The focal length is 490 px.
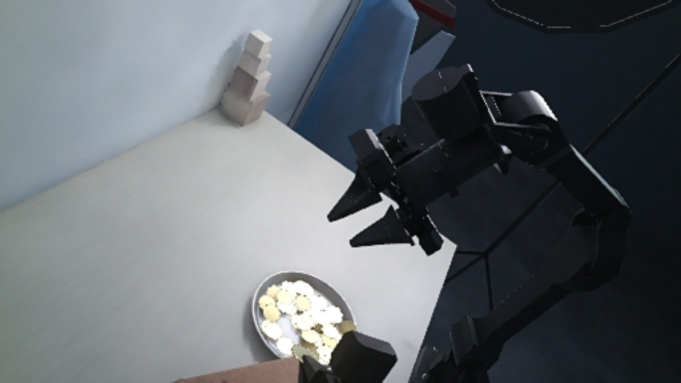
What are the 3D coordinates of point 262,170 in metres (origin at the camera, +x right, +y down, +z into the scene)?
(-0.180, -0.048, 1.135)

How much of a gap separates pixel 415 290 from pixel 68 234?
0.69 m

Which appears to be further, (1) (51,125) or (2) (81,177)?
(2) (81,177)

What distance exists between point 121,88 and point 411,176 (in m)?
0.55

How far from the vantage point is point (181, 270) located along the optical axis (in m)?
0.83

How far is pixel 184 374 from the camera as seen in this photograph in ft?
2.33

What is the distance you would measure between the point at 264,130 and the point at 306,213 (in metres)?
0.28

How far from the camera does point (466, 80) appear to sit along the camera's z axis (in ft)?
1.68

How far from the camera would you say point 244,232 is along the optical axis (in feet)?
3.18

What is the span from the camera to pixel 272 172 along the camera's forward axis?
1148 millimetres

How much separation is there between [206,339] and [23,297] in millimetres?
261

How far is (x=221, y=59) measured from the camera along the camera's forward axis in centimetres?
108.7

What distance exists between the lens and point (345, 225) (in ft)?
3.72

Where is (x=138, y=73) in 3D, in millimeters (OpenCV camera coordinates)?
(-347, -203, 847)

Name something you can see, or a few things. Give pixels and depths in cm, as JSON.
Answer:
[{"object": "cube", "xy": [241, 112], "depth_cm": 120.1}, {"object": "light grey plate", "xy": [278, 281], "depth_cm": 91.1}]

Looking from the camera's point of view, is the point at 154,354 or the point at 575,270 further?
the point at 154,354

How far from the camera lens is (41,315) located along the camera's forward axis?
26.60 inches

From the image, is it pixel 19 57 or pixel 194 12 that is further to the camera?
pixel 194 12
